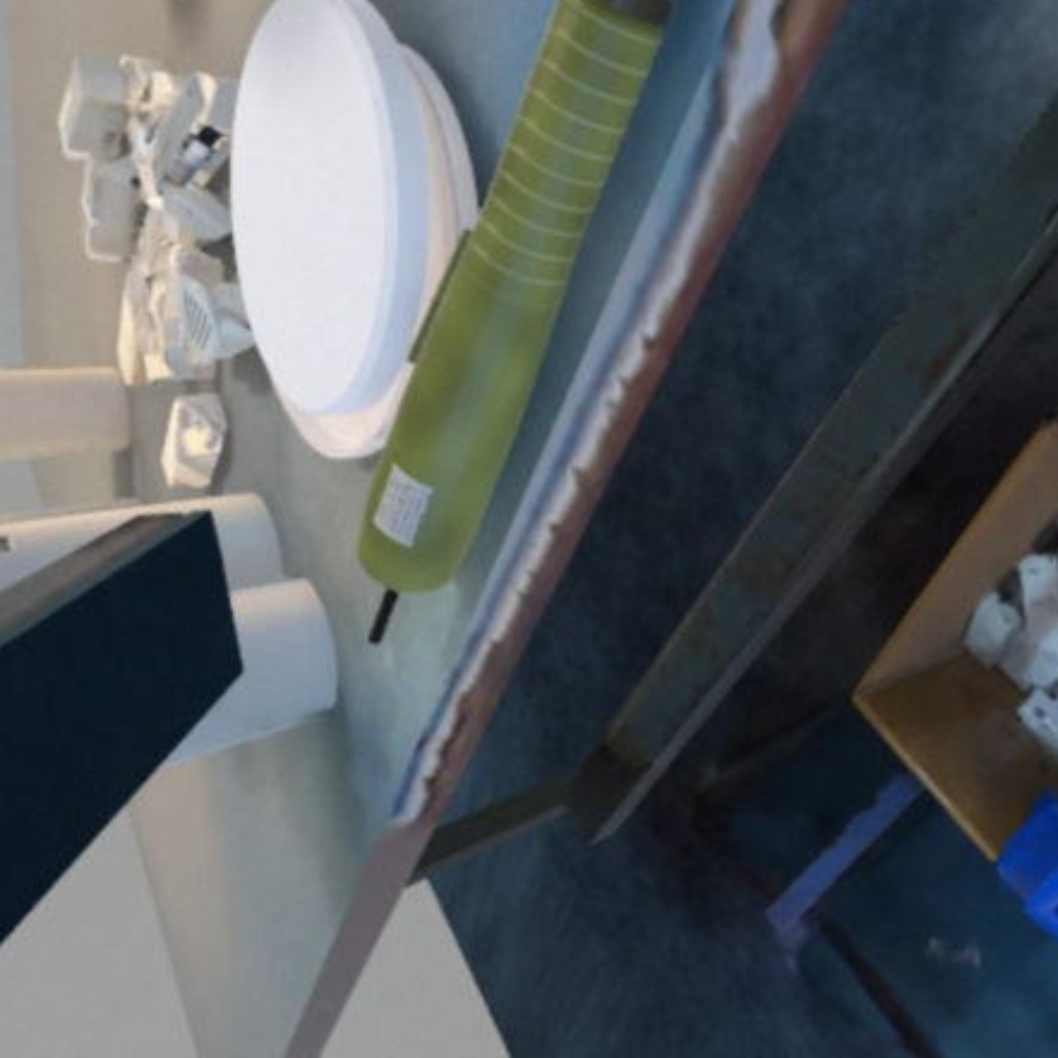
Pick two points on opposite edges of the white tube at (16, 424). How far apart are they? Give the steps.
True size ≈ 8.6 cm
Endpoints: (11, 367), (20, 457)
Size in the image = √((20 - 11)² + (457 - 367)²) = 90 px
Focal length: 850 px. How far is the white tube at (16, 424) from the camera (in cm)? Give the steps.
Depth = focal length × true size / size in the image = 850 × 8.6 / 90 = 81.2 cm
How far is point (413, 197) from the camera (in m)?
0.295
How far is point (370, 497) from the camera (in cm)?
32.2
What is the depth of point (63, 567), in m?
0.079
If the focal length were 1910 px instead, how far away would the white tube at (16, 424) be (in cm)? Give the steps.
Depth = focal length × true size / size in the image = 1910 × 8.6 / 90 = 182.5 cm
